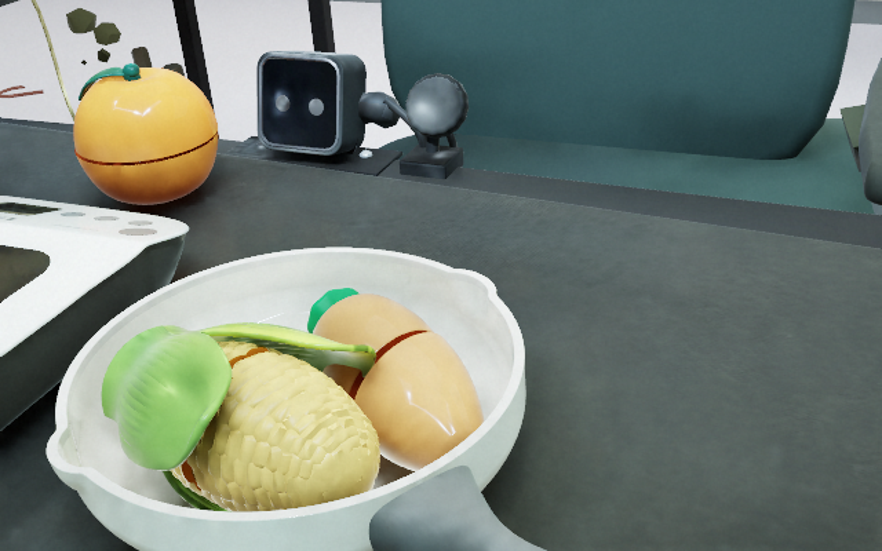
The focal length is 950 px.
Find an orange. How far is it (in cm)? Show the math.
Position in the image: (108, 117)
Edge pixels: (76, 112), (214, 112)
Size in pixels = 214 - 76 = 138 px
True size ~ 5.5 cm
Distance from the camera = focal length * true size / size in pixels = 950 * 5.5 / 138 = 37.9 cm
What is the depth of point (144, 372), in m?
0.224
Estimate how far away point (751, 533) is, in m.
0.226
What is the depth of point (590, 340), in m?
0.301
